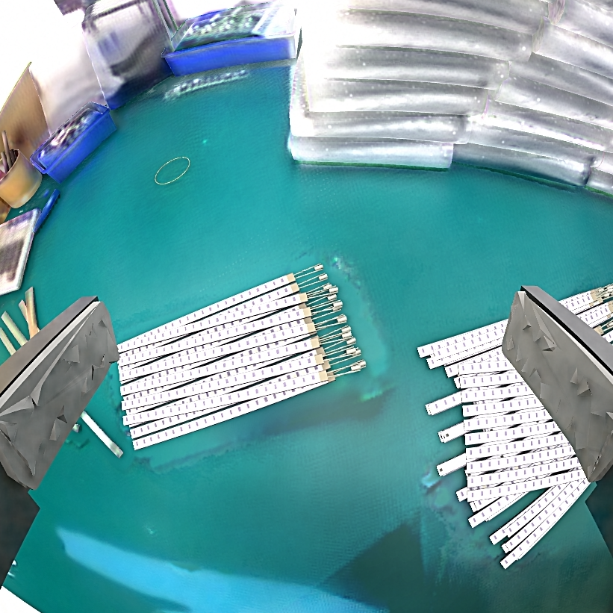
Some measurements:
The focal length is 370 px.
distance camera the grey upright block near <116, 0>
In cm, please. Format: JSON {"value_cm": 45.4}
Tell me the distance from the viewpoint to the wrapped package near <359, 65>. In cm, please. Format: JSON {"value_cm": 31.1}
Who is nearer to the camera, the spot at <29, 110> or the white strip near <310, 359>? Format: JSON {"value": "white strip near <310, 359>"}
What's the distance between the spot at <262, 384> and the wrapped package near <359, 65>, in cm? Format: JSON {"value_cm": 33.7}
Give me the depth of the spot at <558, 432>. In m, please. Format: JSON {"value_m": 0.293}
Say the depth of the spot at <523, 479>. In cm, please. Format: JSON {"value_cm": 27.9}
